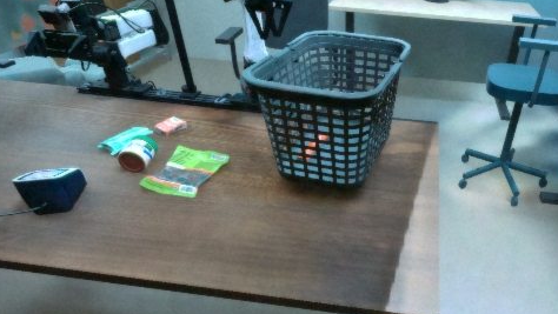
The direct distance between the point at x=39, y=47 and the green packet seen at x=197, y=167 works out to 23 inches.
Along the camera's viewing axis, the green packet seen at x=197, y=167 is 44 inches out.
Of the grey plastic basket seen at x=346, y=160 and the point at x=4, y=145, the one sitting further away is the point at x=4, y=145.
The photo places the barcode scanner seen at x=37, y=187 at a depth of 39 inches.
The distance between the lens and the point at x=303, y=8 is 99 inches.
